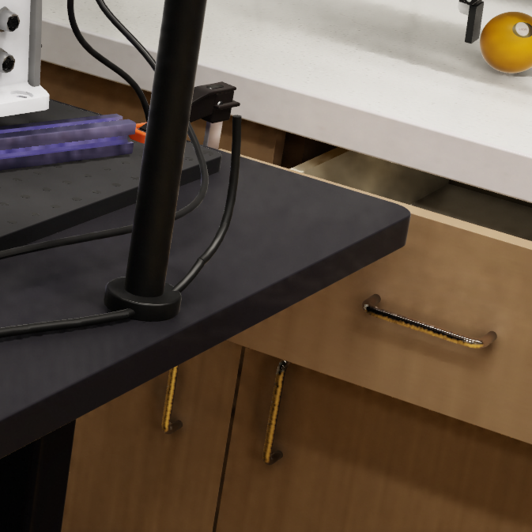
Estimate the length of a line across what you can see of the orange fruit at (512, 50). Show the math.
Real size ≈ 5.7 cm
Endpoints: (512, 11), (512, 73)
Apparent size = 73 − 11 = 62 px
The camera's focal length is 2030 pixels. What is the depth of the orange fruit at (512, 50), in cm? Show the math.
Depth = focal length × real size ÷ apparent size = 2030 × 5.7 ÷ 62 = 186.6 cm
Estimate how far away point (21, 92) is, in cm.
145.3
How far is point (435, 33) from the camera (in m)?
2.019
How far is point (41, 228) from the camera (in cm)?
135.6
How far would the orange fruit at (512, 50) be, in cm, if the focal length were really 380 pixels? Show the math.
Depth = focal length × real size ÷ apparent size = 380 × 5.7 ÷ 62 = 34.9 cm
